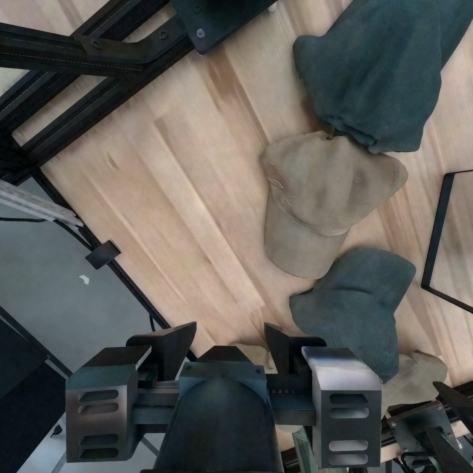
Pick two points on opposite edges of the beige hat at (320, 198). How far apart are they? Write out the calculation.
Actual size ~ 15.9 cm
Endpoints: (264, 148), (352, 226)
Size in pixels = sqrt((352 - 264)**2 + (226 - 148)**2) = 118 px
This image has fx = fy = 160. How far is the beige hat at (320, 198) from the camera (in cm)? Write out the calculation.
Depth = focal length * actual size / size in pixels = 160 * 15.9 / 118 = 21.6 cm
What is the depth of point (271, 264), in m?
0.293
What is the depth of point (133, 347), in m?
0.109
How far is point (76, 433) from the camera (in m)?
0.086
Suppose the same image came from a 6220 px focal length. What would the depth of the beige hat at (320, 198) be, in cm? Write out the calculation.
Depth = focal length * actual size / size in pixels = 6220 * 15.9 / 118 = 838.1 cm
